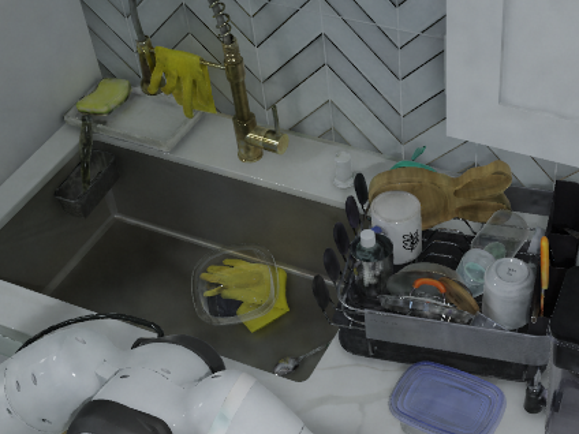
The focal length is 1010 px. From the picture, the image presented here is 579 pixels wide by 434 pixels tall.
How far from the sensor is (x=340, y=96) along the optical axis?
192.8 cm

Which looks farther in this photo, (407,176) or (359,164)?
(359,164)

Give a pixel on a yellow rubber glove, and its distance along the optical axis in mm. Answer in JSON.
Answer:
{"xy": [191, 85], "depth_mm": 1938}

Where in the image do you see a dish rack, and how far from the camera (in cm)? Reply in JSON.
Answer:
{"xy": [564, 254], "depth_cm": 158.4}

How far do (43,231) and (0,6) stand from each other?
0.445m

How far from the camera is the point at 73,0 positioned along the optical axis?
6.851ft

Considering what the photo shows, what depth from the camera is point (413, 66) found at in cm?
179.5

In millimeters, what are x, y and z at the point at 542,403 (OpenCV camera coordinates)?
(376, 277, 1475)

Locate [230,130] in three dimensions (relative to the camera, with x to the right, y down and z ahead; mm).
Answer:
(-119, -175, 2088)

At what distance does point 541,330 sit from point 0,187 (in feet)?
3.654

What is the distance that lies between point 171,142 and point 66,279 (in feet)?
1.230

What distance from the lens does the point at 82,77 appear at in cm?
217.4

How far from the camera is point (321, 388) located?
158.4 cm

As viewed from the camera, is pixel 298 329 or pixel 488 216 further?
pixel 298 329

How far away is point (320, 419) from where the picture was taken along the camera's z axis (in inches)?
60.67

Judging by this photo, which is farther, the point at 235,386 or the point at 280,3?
the point at 280,3

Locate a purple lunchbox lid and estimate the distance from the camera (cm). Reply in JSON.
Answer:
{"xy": [449, 415], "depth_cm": 143.9}

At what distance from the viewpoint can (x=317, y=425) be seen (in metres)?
1.534

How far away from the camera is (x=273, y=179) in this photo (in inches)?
77.25

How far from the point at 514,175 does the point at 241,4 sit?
0.593 m
